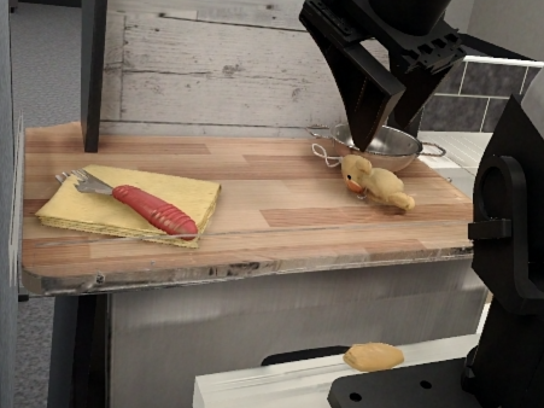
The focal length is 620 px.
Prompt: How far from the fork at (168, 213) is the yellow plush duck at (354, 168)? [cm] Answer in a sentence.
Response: The estimated distance from the fork at (168, 213) to the yellow plush duck at (354, 168) is 18.7 cm.

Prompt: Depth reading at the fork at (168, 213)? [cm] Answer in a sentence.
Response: The estimated depth of the fork at (168, 213) from the camera is 45.5 cm.

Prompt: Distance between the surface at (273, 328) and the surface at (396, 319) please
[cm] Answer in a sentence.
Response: The 3D distance between the surface at (273, 328) and the surface at (396, 319) comes to 11.5 cm.

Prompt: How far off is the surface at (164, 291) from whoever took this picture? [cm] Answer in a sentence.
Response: Looking through the camera, the surface at (164, 291) is about 45.8 cm away.

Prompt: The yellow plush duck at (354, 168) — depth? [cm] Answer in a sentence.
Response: The camera is separated from the yellow plush duck at (354, 168) by 56.3 cm.

